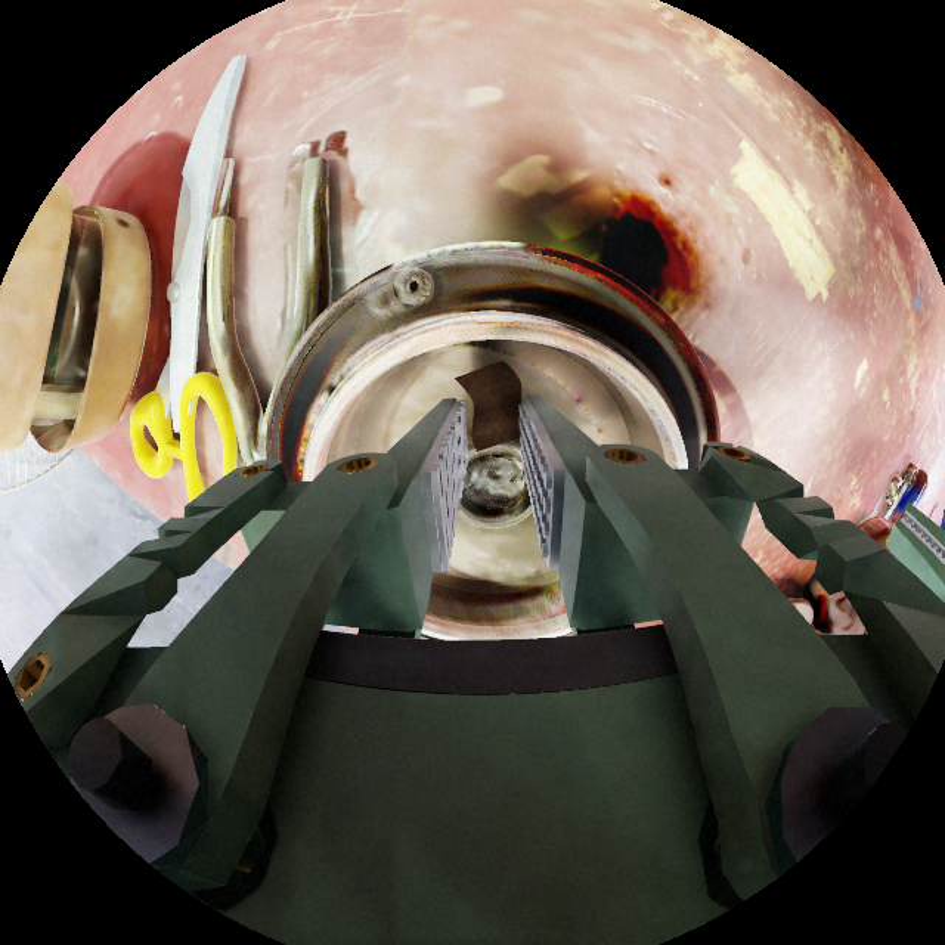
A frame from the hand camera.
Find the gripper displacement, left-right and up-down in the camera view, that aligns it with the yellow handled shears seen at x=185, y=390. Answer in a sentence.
The offset is 5.9 in left and 0.8 in up.
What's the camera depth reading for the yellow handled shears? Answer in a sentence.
Its depth is about 5.1 in.
